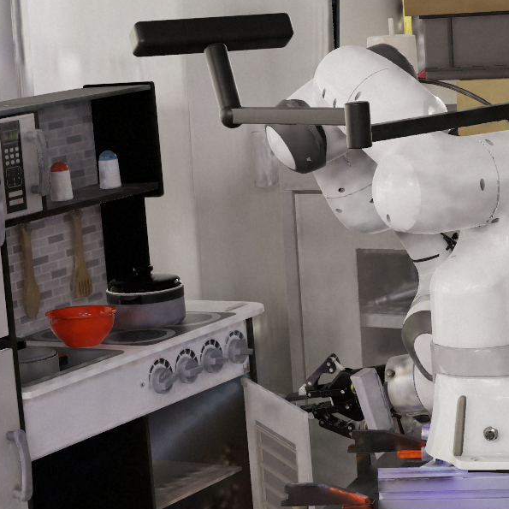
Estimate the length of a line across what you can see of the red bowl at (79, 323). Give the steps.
Real size ≈ 9.3 cm
Edge pixels: (50, 326), (112, 326)
Size in the image = 112 − 50 = 62 px
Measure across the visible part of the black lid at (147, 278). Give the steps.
Real size ≈ 10.9 cm
Edge pixels: (108, 283), (177, 275)
Size in the image = √((177 − 108)² + (283 − 275)²) = 69 px
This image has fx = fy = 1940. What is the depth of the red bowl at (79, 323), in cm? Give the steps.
Distance = focal length × real size / size in the image = 1940 × 9.3 / 62 = 291.0 cm
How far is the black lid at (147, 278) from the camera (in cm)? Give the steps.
Distance = focal length × real size / size in the image = 1940 × 10.9 / 69 = 306.5 cm
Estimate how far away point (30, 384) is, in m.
2.673
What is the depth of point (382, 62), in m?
2.457
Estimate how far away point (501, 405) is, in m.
2.304
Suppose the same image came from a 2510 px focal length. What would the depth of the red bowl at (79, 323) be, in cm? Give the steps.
Distance = focal length × real size / size in the image = 2510 × 9.3 / 62 = 376.5 cm
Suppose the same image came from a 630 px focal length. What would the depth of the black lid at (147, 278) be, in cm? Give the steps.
Distance = focal length × real size / size in the image = 630 × 10.9 / 69 = 99.5 cm
